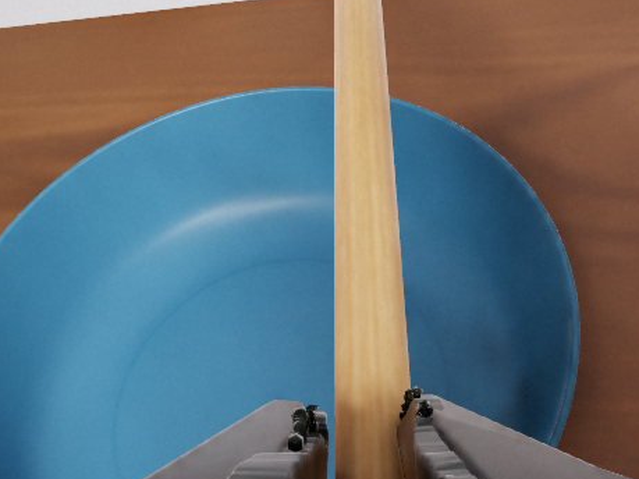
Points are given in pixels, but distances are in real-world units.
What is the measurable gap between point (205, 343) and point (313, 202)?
0.219ft

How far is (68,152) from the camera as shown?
17.82 inches

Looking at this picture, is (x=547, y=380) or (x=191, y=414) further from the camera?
(x=191, y=414)

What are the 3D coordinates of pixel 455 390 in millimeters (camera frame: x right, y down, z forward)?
(45, 49, 342)

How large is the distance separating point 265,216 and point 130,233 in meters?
0.05

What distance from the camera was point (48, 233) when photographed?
37.2cm

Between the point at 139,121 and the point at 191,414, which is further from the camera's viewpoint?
the point at 139,121

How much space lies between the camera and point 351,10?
15.0cm

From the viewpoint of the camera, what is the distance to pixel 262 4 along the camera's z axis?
483 mm

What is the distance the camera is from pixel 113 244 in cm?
39.0

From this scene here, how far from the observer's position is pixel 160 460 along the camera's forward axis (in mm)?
351

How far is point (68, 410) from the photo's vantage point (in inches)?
14.44

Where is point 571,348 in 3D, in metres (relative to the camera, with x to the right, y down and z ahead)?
(0.070, 0.030, 0.289)

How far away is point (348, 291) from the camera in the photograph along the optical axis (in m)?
0.10

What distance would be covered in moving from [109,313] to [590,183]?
0.604ft

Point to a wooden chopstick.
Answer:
(365,396)

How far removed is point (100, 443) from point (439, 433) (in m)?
0.31

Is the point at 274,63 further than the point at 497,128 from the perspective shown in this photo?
Yes
